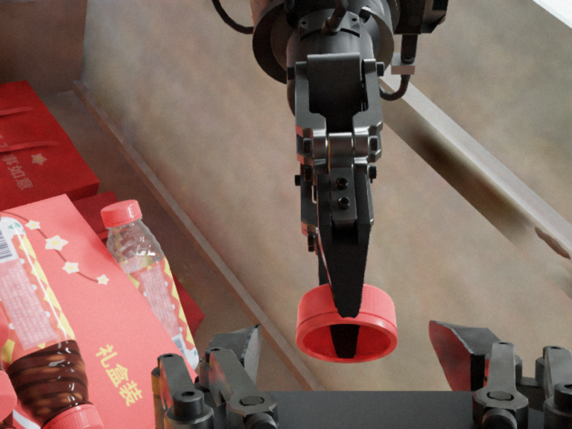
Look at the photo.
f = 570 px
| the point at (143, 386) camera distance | 516 mm. |
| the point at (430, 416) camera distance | 125 mm. |
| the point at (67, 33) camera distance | 1198 mm. |
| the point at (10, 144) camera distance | 984 mm. |
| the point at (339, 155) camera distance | 234 mm. |
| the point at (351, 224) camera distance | 222 mm. |
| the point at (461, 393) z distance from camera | 137 mm. |
